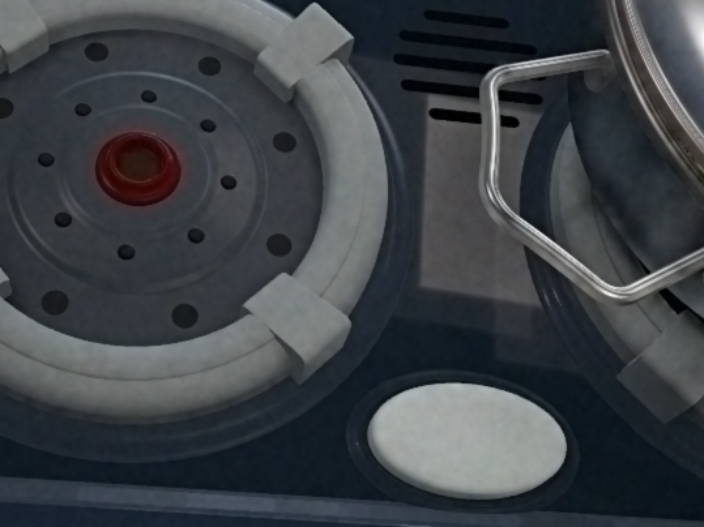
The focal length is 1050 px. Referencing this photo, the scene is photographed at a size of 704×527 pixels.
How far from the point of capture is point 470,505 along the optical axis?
0.508 ft

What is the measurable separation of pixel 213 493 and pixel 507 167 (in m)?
0.076

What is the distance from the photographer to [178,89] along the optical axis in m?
0.173

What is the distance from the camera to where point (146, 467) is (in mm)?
148

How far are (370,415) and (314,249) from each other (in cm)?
2.6

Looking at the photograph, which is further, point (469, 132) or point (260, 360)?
point (469, 132)

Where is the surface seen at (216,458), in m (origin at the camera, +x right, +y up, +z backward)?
(-0.019, -0.028, -0.150)

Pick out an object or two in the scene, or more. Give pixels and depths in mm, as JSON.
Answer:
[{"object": "white oval disc", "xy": [491, 458], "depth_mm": 155}]

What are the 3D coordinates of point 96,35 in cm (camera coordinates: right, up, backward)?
(-4.4, 3.9, -17.5)

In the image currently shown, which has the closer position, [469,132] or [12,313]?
[12,313]

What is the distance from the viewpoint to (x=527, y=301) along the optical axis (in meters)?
0.172

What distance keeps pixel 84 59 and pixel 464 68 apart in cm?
6.8

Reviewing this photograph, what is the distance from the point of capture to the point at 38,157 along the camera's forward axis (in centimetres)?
16.1

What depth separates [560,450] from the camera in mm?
158

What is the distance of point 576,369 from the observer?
0.554ft

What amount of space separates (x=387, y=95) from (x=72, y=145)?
0.056 metres

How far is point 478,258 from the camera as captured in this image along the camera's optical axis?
6.85 inches

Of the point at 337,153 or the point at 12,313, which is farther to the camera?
the point at 337,153
